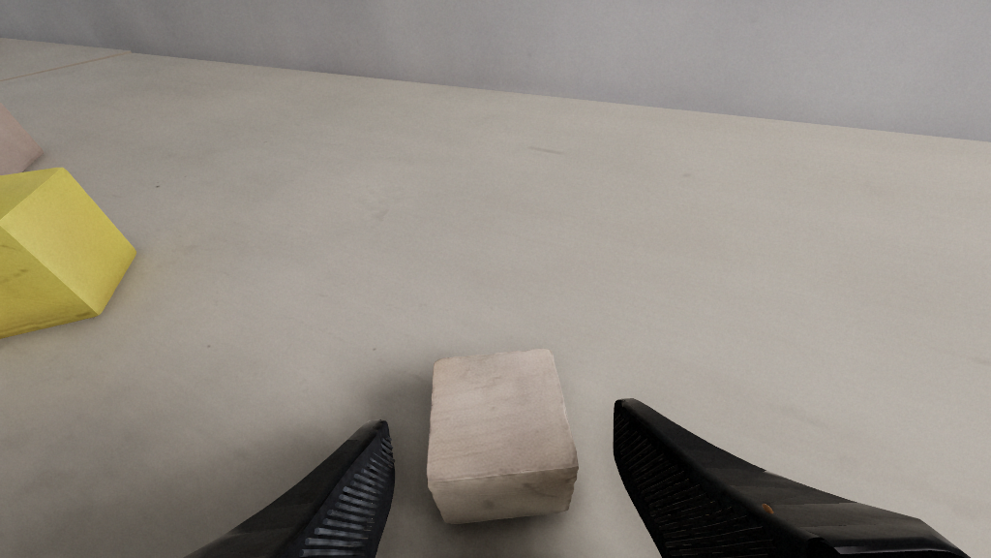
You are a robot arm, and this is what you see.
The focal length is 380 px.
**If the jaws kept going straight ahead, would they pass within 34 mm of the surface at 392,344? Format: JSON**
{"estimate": false}

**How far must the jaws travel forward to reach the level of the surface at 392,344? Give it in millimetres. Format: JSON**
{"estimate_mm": 68}

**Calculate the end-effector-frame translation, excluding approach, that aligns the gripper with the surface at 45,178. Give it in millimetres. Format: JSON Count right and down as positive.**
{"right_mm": -229, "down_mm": -81}

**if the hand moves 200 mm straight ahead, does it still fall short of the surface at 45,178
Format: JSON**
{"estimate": false}

